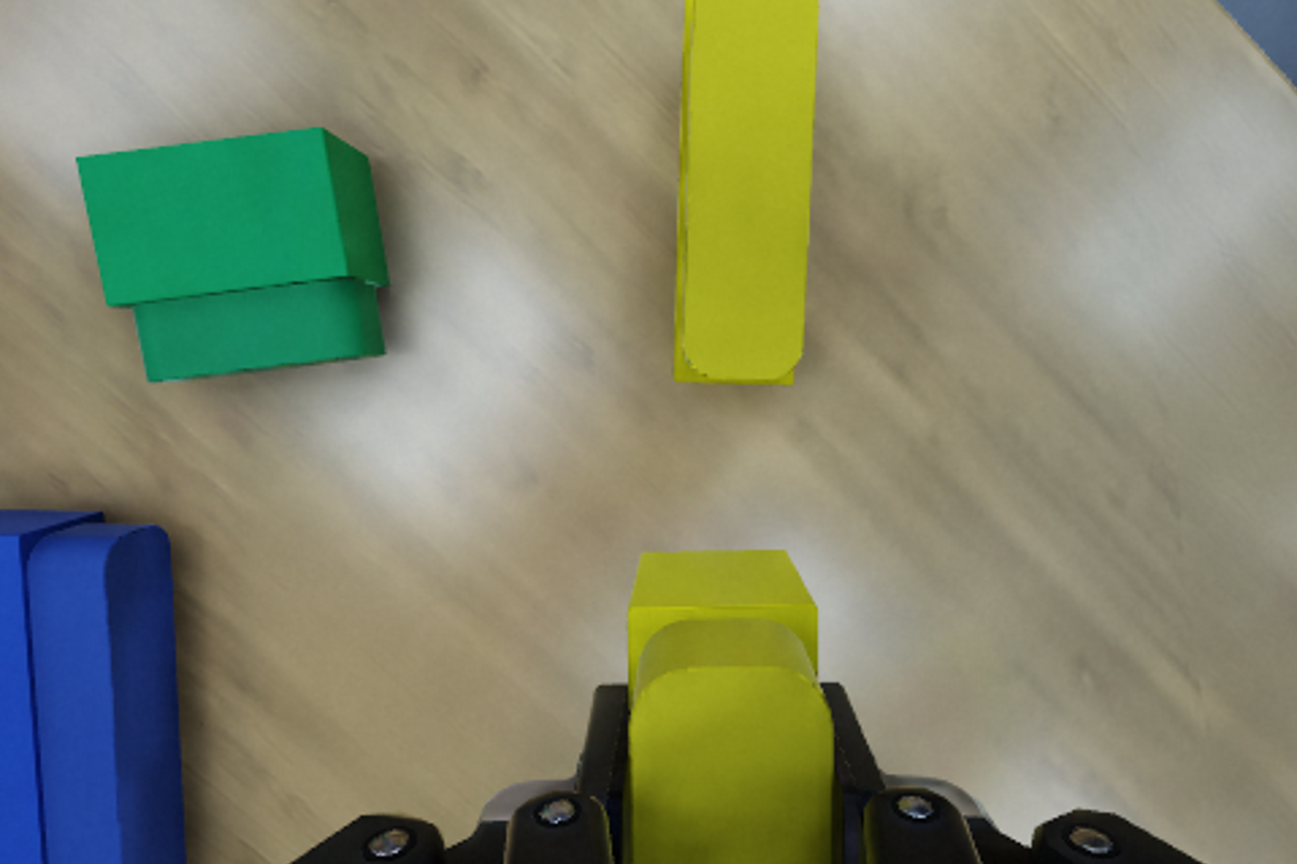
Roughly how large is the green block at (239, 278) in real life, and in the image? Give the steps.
True span ≈ 6.0 cm
Edges: (222, 138), (252, 373)
Span in pixels = √((252 − 222)² + (373 − 138)²) = 237 px
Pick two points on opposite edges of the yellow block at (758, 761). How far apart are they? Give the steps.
True span ≈ 2.8 cm
Edges: (631, 761), (833, 761)
Span in pixels = 833 − 631 = 202 px
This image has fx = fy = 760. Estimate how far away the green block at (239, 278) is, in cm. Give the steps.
Depth = focal length × true span / span in pixels = 760 × 6.0 / 237 = 19.2 cm
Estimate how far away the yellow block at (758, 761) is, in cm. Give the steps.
Depth = focal length × true span / span in pixels = 760 × 2.8 / 202 = 10.5 cm
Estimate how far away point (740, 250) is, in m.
0.173
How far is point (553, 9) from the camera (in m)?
0.222
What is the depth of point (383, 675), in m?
0.242
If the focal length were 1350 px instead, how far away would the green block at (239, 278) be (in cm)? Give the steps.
Depth = focal length × true span / span in pixels = 1350 × 6.0 / 237 = 34.2 cm
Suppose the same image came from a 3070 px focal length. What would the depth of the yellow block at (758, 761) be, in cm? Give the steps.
Depth = focal length × true span / span in pixels = 3070 × 2.8 / 202 = 42.6 cm
